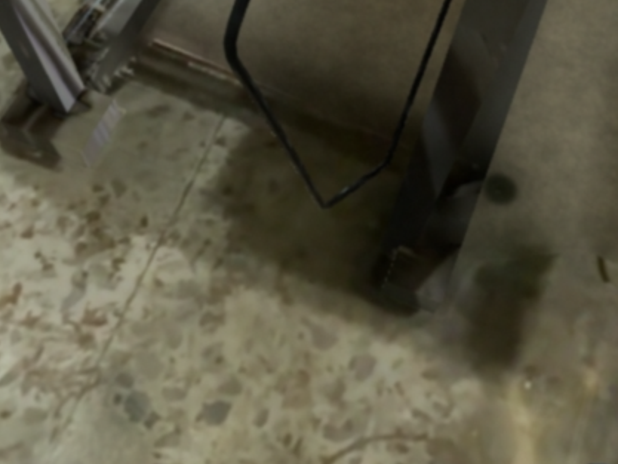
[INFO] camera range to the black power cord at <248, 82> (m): 0.385
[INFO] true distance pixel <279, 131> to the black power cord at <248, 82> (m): 0.067
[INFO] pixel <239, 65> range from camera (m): 0.369
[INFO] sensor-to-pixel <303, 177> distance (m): 0.525
